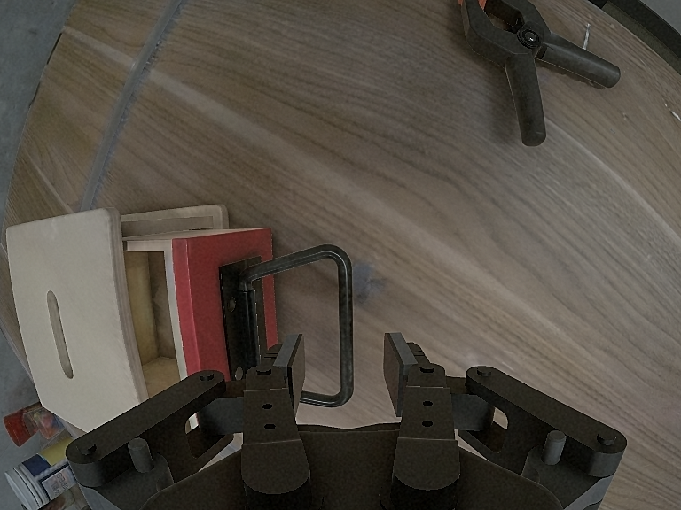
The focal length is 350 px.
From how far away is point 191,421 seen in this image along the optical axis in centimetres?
16.1

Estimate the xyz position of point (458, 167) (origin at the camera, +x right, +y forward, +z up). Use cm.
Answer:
(7.3, 20.5, 5.4)

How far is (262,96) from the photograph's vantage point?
9.14 inches

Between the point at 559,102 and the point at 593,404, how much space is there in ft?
0.697

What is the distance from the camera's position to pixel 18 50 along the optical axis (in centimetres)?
25.7

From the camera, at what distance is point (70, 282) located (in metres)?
0.159

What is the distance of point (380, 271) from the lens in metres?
0.226

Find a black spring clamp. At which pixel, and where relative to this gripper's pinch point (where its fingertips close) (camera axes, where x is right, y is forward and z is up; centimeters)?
(546, 47), offset (12.1, 1.1, 16.9)

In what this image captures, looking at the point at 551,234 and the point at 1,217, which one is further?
the point at 1,217

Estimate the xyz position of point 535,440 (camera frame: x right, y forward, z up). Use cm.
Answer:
(5.1, 7.4, -4.9)

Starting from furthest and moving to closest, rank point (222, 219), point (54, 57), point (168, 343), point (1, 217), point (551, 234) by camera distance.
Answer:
1. point (1, 217)
2. point (54, 57)
3. point (168, 343)
4. point (222, 219)
5. point (551, 234)

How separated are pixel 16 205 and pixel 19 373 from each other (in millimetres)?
476

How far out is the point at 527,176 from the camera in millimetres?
194

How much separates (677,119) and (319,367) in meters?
0.322

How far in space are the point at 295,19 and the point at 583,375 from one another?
32.9 centimetres

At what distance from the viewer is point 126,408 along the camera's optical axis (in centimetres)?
15.9

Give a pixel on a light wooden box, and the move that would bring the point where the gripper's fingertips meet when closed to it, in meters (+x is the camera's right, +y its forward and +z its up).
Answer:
(81, 302), offset (-0.146, 0.009, 0.019)

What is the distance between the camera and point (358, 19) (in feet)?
0.678

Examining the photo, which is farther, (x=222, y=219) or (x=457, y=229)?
(x=222, y=219)
